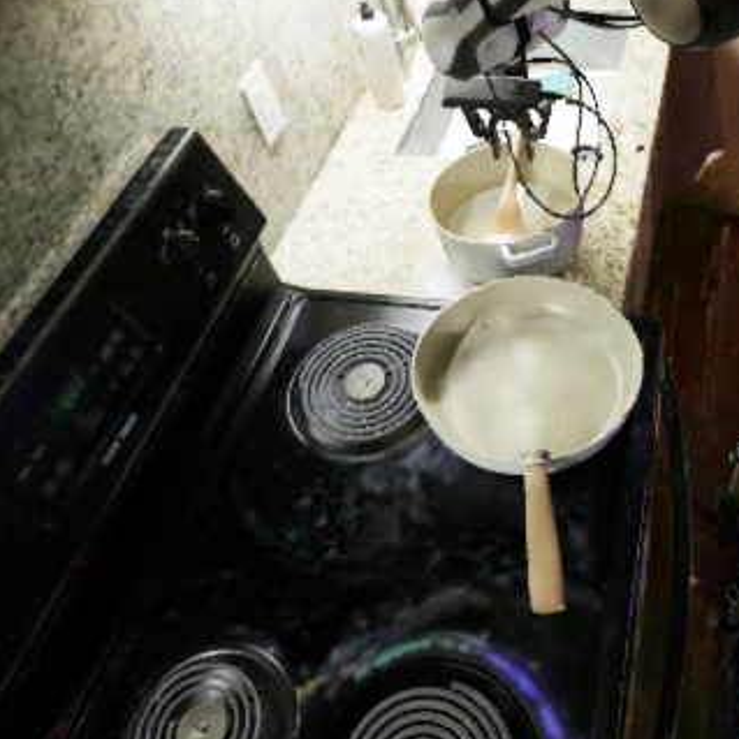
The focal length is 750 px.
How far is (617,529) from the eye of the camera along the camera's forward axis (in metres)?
0.82

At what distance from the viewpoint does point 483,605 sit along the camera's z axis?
0.81m

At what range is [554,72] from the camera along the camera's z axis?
172.1cm

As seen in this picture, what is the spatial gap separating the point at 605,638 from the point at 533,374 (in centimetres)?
34.2

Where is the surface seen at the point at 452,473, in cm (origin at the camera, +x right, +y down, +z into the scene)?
(10.6, 12.8, 92.0)

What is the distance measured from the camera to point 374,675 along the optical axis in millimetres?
802

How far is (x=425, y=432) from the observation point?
96.7 cm

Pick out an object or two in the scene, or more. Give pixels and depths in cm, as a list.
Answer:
- frying pan (480, 388): 96.7 cm

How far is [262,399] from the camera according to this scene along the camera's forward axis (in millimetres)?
1070

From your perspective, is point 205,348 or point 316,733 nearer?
point 316,733

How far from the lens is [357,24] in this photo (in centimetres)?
140.8

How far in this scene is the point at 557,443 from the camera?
0.89 m

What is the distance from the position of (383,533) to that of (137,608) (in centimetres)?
29.1

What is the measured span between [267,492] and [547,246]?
0.50 m

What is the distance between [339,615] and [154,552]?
0.25 m

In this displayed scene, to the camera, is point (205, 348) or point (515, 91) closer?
point (515, 91)

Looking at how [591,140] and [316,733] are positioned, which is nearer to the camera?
[316,733]

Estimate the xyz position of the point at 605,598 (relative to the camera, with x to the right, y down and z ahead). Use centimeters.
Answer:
(25.4, 24.5, 77.8)
